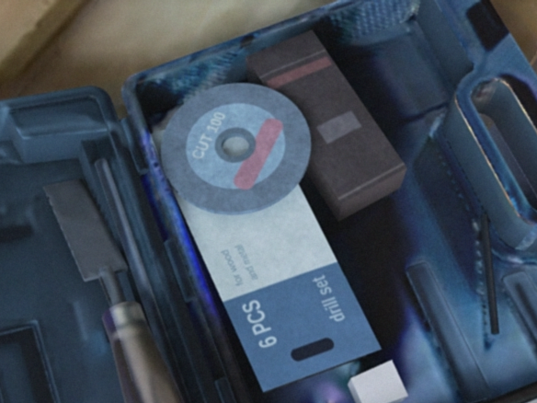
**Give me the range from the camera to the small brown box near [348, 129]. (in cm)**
~41.3 cm

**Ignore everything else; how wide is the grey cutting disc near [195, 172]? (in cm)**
~8.7 cm

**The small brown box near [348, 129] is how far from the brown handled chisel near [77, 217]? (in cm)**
~16.6 cm

